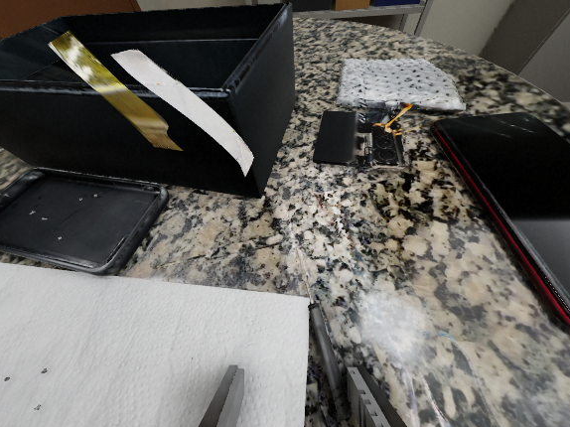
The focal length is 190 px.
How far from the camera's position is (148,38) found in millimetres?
191

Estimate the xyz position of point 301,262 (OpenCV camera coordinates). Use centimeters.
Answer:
(1.0, 2.9, 10.9)

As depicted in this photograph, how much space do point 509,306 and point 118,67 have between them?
388mm

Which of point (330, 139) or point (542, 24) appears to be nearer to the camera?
point (330, 139)

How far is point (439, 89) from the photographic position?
18.3 cm

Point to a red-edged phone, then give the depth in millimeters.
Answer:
(534, 211), 112 millimeters

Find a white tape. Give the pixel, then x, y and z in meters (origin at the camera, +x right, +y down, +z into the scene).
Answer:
(185, 105), at (-0.046, -0.049, 0.089)

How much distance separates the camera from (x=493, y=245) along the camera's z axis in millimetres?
109

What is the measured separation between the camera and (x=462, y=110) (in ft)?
0.580

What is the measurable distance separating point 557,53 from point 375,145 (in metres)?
1.843

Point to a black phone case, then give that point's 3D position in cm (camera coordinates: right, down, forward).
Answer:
[87,231], at (-14.1, 1.4, 13.3)

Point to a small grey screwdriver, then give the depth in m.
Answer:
[337,394], 0.073 m

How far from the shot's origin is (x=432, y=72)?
0.653 feet

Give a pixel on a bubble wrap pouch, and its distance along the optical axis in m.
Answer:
(412,88), 0.191 m

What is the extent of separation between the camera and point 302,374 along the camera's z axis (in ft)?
0.265

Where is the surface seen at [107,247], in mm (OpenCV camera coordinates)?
(-119, 24, 124)

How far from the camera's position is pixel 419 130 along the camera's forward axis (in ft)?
0.562

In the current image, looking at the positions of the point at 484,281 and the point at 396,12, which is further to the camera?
the point at 396,12

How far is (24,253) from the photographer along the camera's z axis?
0.382ft

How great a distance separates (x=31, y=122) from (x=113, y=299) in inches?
5.27

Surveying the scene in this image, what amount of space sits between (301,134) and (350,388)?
0.593 ft

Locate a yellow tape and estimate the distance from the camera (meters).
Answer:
(147, 117), 0.101 meters

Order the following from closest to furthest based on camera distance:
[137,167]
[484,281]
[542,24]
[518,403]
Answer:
[518,403] < [484,281] < [137,167] < [542,24]
